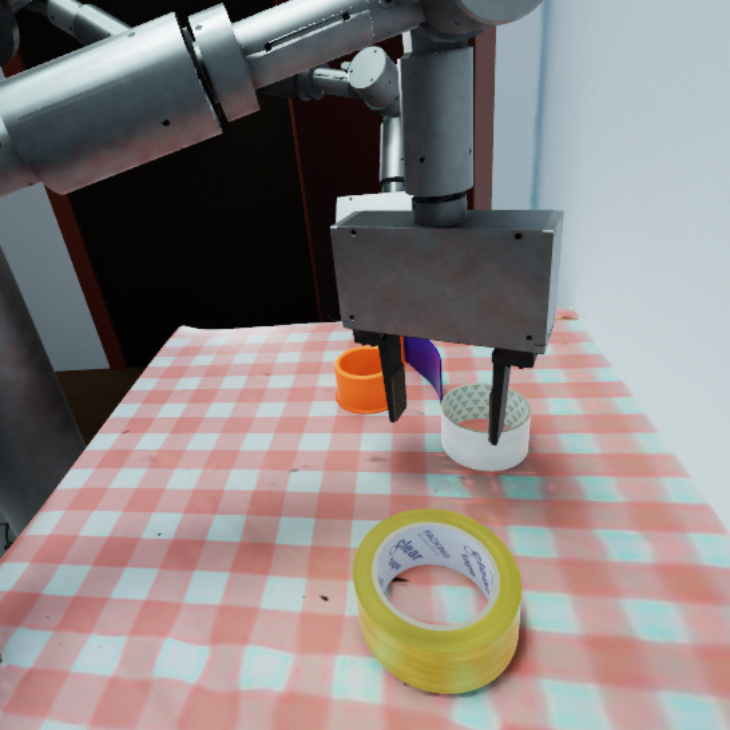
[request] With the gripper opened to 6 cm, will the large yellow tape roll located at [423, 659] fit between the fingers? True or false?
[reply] False.
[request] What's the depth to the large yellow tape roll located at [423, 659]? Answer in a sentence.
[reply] The camera is separated from the large yellow tape roll located at [423, 659] by 30.7 cm.
